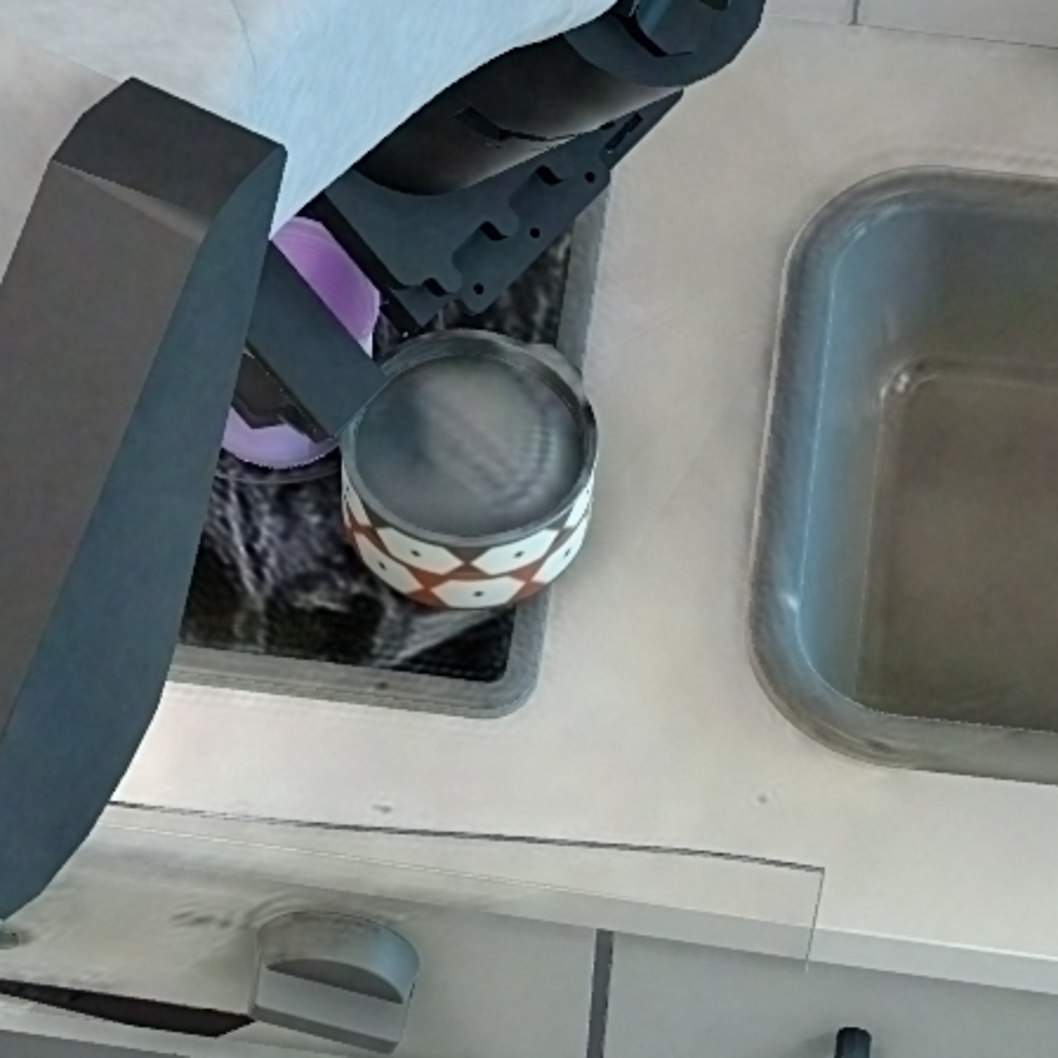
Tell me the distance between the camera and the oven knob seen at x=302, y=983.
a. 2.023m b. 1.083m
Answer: b
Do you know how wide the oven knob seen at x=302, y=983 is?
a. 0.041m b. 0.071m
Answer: a
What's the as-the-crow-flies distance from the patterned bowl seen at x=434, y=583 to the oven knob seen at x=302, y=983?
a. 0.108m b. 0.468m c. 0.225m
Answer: a
